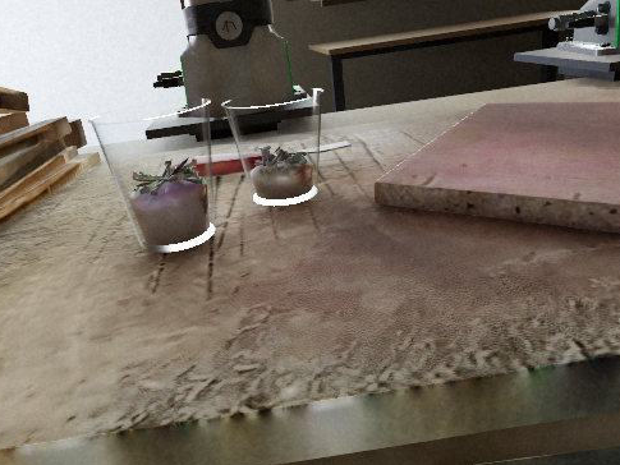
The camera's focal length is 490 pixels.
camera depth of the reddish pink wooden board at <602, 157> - 31 centimeters.
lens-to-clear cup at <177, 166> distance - 26 centimeters.
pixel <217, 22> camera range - 58 centimeters.
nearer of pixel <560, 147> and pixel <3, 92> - Pixel <560, 147>.
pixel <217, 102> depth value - 62 centimeters.
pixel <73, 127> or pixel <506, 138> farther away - Pixel <73, 127>.
